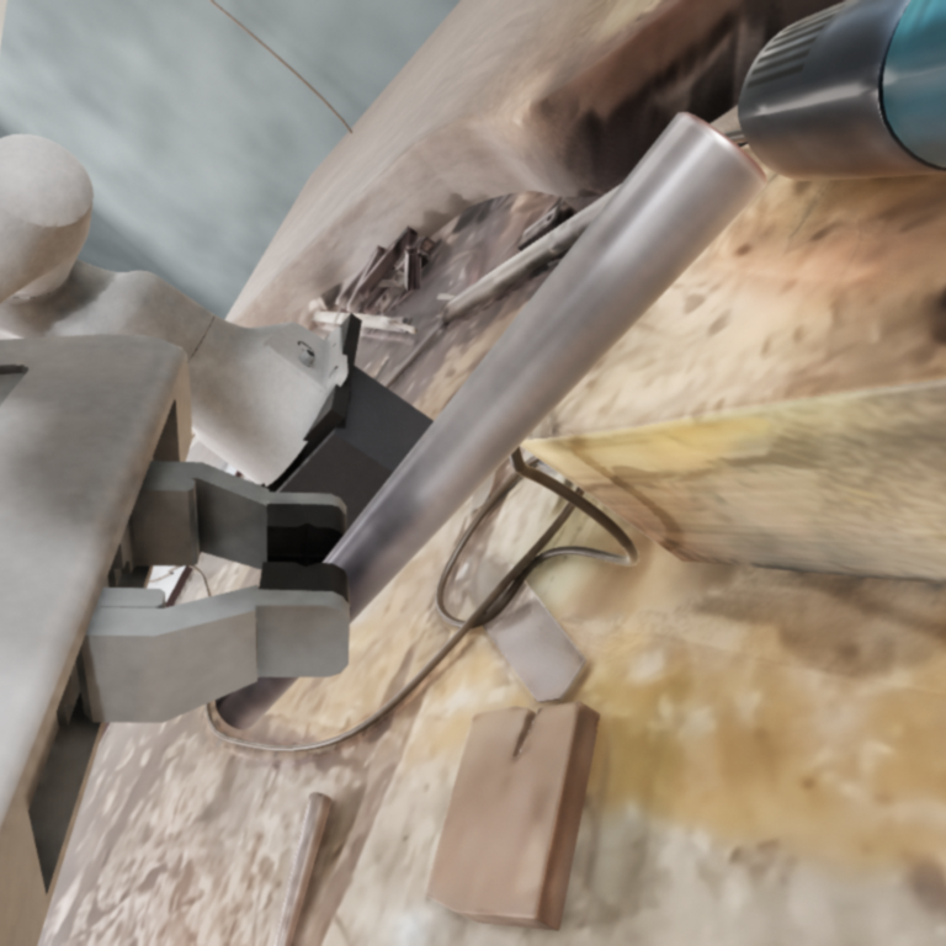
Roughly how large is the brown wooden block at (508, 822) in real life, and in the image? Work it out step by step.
Actual size: about 12.2 cm
Edges: (490, 923), (530, 710)
Size in the image = sqrt((530 - 490)^2 + (923 - 710)^2) = 217 px
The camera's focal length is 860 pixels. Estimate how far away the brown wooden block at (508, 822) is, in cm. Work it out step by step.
Distance = focal length * actual size / size in the image = 860 * 12.2 / 217 = 48.4 cm
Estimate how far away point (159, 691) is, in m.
0.156
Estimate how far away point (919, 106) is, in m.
0.262
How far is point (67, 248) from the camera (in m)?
0.769
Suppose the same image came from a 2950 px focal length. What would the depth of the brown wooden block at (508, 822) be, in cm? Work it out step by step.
Distance = focal length * actual size / size in the image = 2950 * 12.2 / 217 = 165.9 cm
